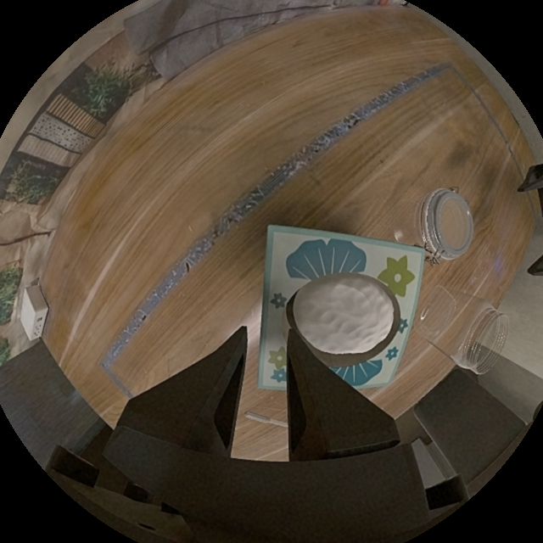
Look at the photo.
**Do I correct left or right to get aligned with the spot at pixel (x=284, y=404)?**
Right.

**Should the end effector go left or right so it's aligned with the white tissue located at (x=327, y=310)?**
Right.

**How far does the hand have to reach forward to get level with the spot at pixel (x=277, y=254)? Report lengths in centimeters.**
2.7 cm.

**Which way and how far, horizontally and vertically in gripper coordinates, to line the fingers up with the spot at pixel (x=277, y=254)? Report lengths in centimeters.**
Right by 0.5 cm and up by 3.7 cm.

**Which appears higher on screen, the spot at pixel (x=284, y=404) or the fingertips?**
The fingertips.

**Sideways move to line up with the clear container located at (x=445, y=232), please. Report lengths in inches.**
Right by 6.9 in.

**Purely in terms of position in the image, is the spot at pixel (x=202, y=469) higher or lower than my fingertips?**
Lower.

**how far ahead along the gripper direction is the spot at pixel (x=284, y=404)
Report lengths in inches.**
3.3 in.

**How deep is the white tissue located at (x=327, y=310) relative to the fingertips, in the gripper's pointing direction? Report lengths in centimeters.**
1.5 cm.

